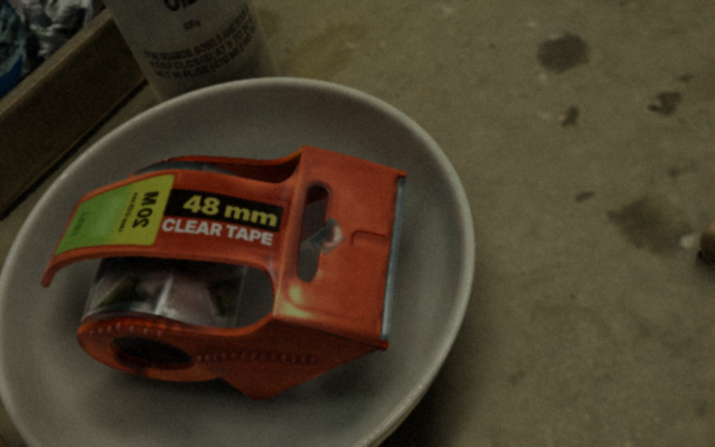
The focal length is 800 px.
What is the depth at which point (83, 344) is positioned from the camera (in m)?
0.231

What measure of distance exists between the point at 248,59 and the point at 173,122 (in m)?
0.042

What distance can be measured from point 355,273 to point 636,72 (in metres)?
0.160

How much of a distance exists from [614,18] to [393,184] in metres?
0.151

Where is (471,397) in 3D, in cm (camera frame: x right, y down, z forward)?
(3.5, 5.4, 24.9)

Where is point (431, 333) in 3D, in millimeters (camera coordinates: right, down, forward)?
(22, 32, 234)

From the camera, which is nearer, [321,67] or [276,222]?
[276,222]

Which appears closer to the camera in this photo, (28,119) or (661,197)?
(661,197)

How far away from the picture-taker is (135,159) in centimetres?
27.6

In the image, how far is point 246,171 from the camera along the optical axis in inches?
9.62

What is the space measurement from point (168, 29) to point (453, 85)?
115mm

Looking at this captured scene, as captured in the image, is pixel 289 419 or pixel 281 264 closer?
pixel 281 264

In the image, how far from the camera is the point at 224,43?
0.934 feet

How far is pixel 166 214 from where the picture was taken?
0.217 m

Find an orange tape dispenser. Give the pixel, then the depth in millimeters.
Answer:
[262, 260], 210 millimeters

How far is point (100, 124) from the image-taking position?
1.130ft

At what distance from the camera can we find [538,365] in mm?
251

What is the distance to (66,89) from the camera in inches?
12.59
